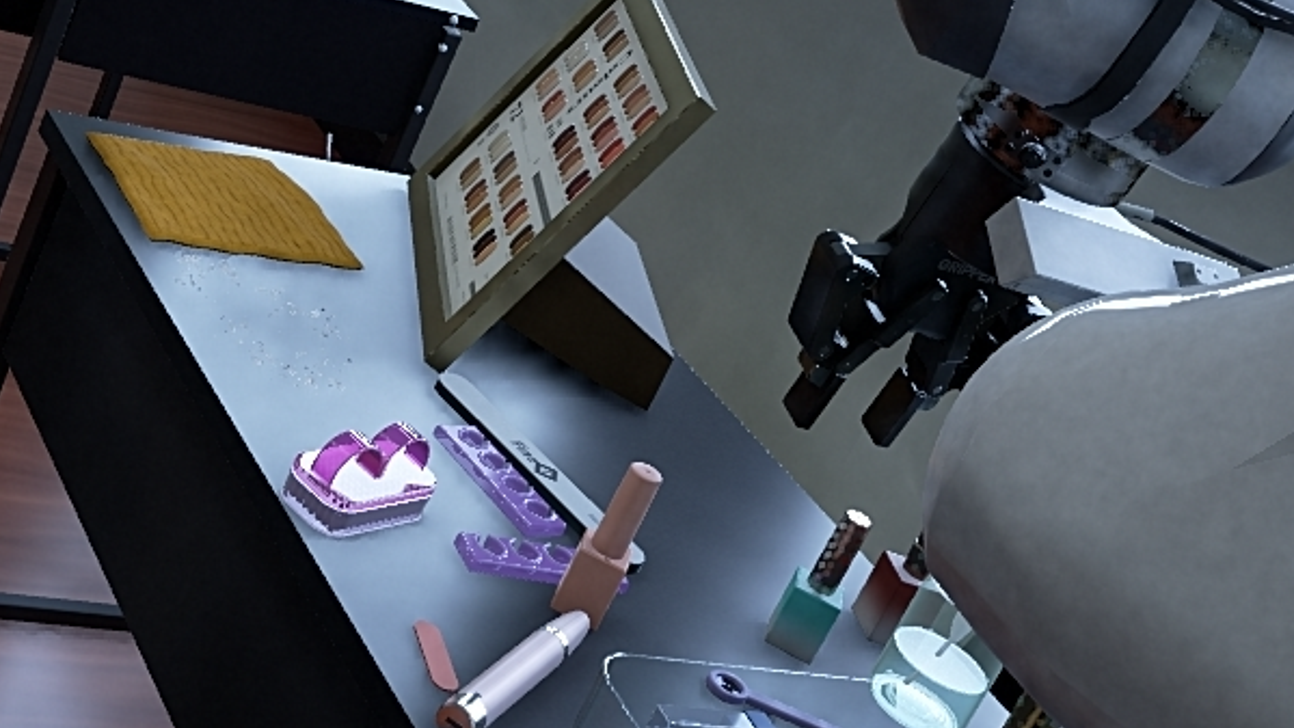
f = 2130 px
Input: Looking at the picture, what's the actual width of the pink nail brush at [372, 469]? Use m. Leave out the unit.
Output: 0.05
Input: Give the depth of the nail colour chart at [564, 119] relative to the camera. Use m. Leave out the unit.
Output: 1.36
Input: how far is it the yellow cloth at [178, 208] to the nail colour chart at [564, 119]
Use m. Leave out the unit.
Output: 0.25
